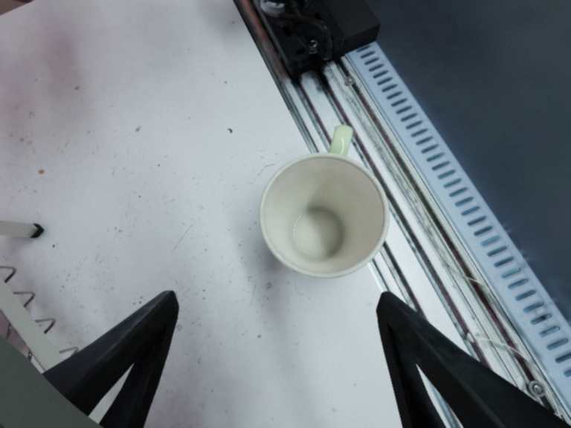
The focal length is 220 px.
How much distance separates the camera from the silver dish rack at pixel <10, 300> (m)? Tell me briefly.
Answer: About 0.167 m from the camera.
Tell me the distance from the viewpoint to the point at <102, 10>. [m] Tell me briefly.
Answer: Approximately 0.340 m.
Looking at this photo, would you say the point at <363, 10> is nearer to the camera than the point at <262, 351>? Reply YES or NO.
Answer: NO
